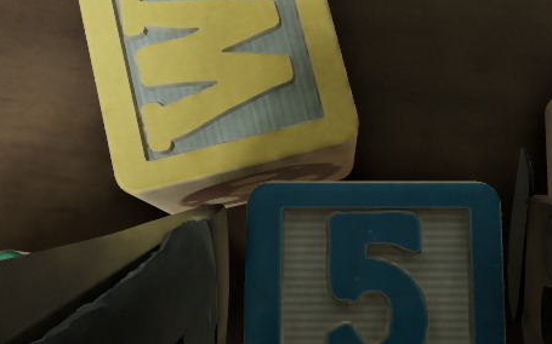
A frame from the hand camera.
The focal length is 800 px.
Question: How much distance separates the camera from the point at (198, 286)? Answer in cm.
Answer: It's about 7.8 cm away.

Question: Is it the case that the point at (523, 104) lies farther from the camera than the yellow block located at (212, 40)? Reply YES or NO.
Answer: YES

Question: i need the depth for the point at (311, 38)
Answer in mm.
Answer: 98 mm from the camera.

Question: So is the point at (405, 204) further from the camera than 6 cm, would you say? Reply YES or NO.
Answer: YES

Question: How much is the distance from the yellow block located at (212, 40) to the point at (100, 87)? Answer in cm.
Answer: Approximately 1.5 cm.

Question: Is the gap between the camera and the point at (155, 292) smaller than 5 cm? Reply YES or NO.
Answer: NO

